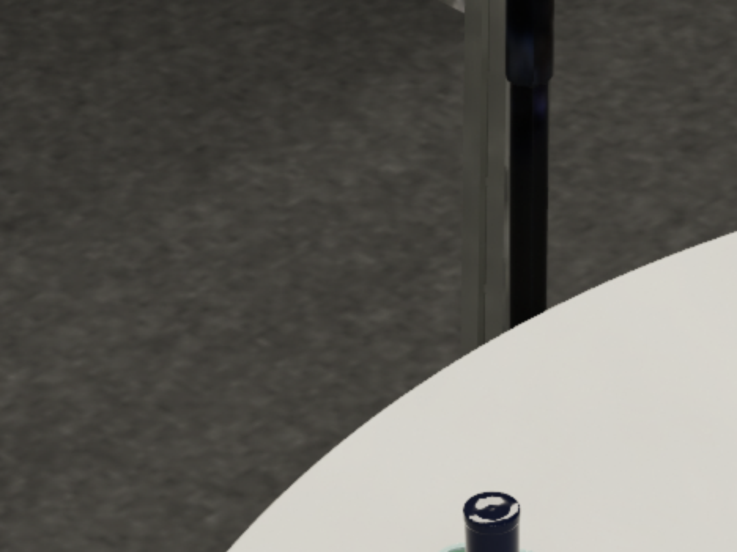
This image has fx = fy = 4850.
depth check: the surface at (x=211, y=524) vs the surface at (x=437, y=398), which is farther the surface at (x=211, y=524)
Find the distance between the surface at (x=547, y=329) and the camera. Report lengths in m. about 2.30 m
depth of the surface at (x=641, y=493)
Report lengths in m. about 2.19 m
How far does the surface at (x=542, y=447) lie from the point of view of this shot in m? about 2.22 m
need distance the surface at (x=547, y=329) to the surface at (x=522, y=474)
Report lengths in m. about 0.12 m
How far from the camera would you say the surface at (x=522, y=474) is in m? about 2.21 m
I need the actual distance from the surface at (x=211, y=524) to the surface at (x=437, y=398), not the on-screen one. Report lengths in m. about 1.16 m
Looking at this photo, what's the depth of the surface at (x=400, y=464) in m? about 2.21 m
